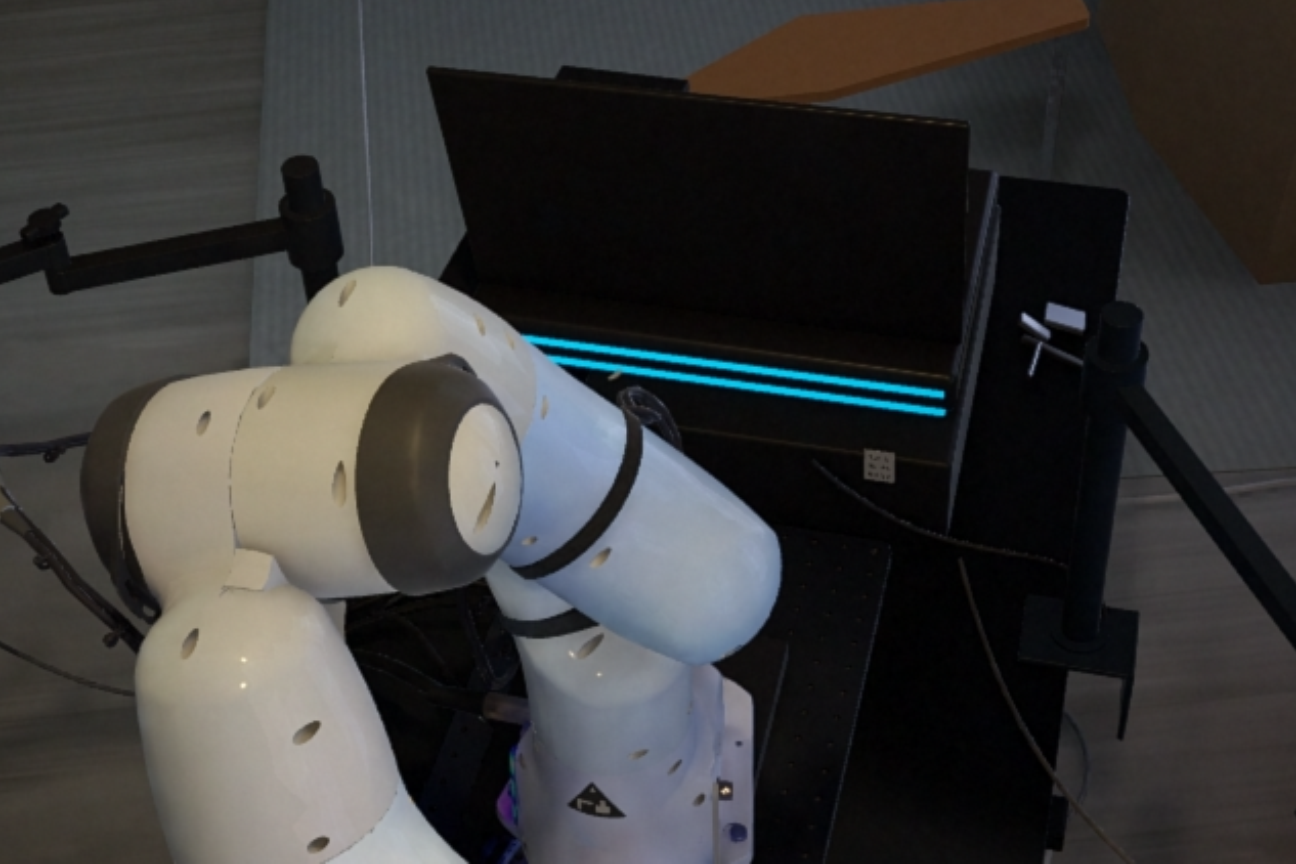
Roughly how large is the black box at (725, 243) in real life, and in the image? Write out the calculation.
True size ≈ 45.4 cm
Edge pixels: (463, 217), (982, 270)
Size in pixels = sqrt((982 - 463)^2 + (270 - 217)^2) = 522 px
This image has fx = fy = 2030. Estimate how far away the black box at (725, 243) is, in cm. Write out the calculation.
Depth = focal length * true size / size in pixels = 2030 * 45.4 / 522 = 176.6 cm
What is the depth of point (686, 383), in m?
1.743
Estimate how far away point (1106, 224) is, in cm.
201.7
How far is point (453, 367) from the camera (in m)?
0.941
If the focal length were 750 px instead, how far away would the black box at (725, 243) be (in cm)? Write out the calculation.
Depth = focal length * true size / size in pixels = 750 * 45.4 / 522 = 65.2 cm
